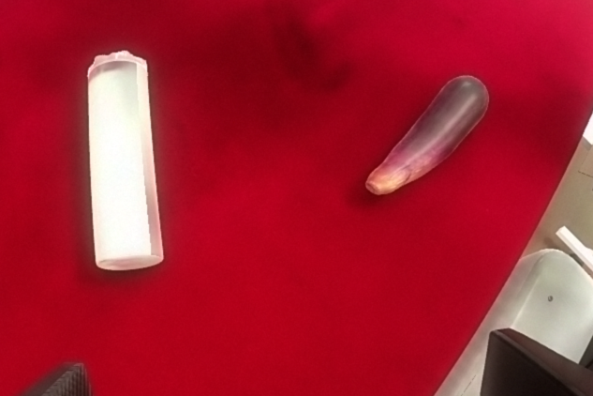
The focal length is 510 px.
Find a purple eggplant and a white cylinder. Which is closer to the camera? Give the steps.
Purple eggplant: pixel (411, 152), depth ≈ 39.1 cm
White cylinder: pixel (114, 209), depth ≈ 33.9 cm
Comparison: 33.9 < 39.1
Closer: white cylinder
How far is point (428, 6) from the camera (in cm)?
47.6
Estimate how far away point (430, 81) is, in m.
0.452
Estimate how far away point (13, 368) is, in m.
0.349
